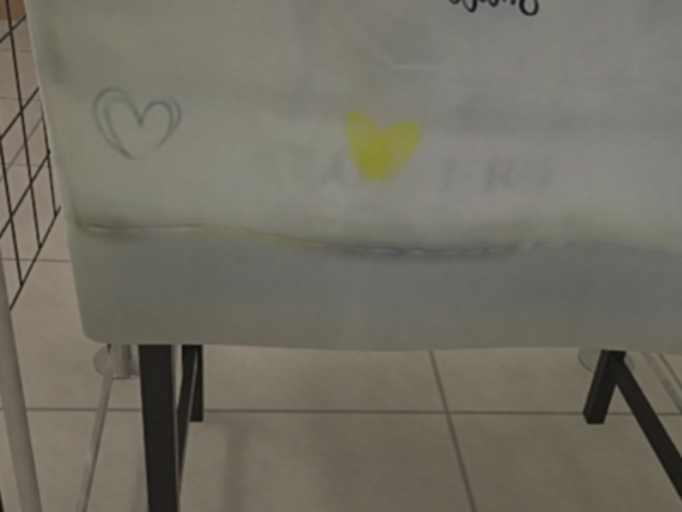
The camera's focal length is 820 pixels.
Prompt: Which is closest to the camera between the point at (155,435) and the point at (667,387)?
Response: the point at (155,435)

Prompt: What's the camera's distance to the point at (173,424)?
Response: 1073 millimetres

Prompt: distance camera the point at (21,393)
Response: 880 millimetres

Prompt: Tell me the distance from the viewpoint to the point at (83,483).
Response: 1323 millimetres

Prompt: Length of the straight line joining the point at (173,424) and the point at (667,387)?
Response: 1083 millimetres

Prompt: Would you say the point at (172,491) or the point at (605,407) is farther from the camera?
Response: the point at (605,407)

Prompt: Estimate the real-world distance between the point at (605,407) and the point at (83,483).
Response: 1075 millimetres

